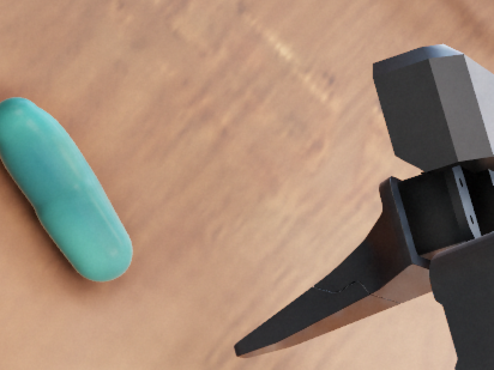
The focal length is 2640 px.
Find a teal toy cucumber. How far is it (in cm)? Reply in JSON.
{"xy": [84, 204], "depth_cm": 88.5}
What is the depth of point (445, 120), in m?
0.797
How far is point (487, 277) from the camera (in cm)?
73.5
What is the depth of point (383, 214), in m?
0.805
